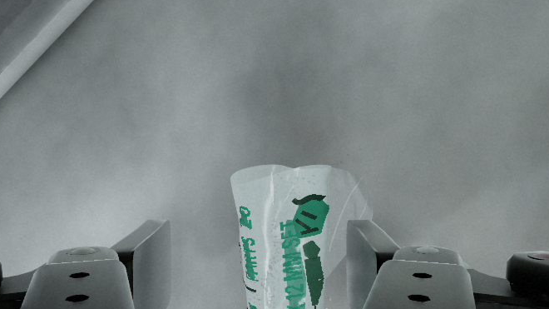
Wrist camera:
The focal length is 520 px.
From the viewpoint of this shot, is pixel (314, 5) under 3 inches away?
no
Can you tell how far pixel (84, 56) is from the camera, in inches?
about 6.2 inches
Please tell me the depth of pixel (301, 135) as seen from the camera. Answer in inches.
about 6.2 inches
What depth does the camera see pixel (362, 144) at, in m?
about 0.156 meters
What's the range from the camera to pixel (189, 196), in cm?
about 16.0 centimeters
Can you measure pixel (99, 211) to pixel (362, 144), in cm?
about 8.4 centimeters
